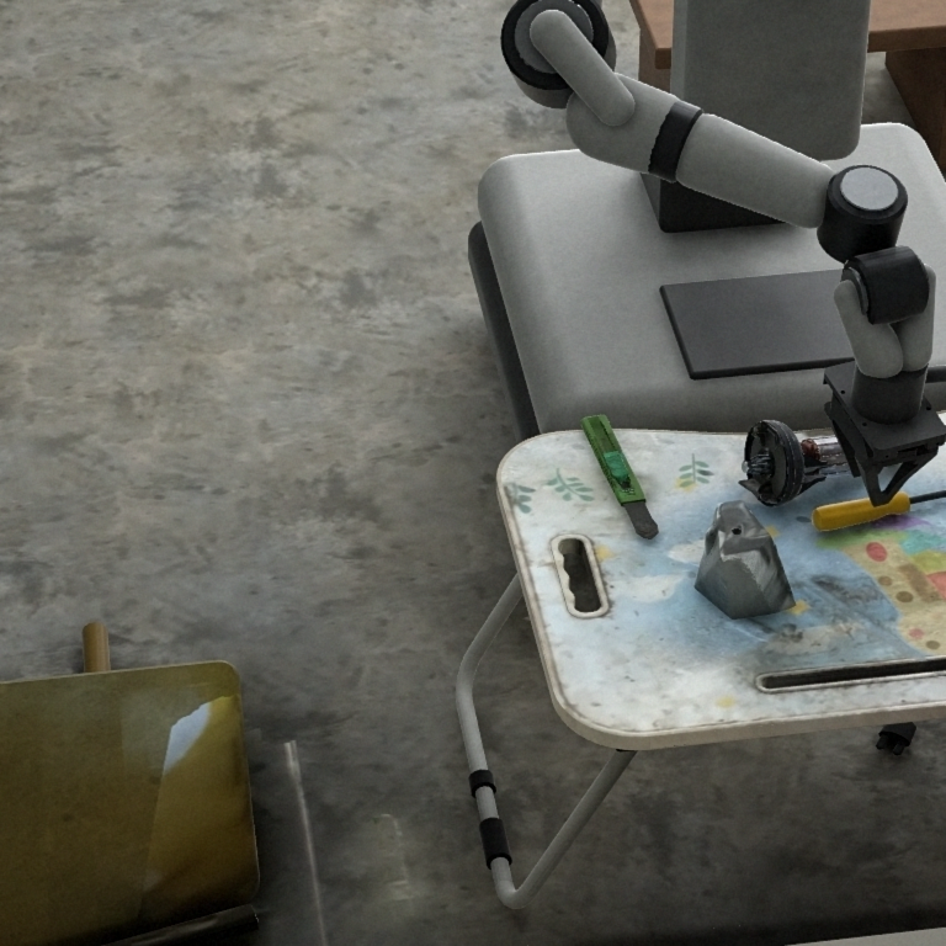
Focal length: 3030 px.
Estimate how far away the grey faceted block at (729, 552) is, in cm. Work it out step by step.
True size ≈ 9.1 cm
Opposite edges: (715, 511), (752, 616)
Size in the image = √((752 − 715)² + (616 − 511)²) = 111 px
Depth = focal length × true size ÷ size in the image = 3030 × 9.1 ÷ 111 = 248.4 cm
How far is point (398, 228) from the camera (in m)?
3.35
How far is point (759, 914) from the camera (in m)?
2.53
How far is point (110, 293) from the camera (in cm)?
325.6
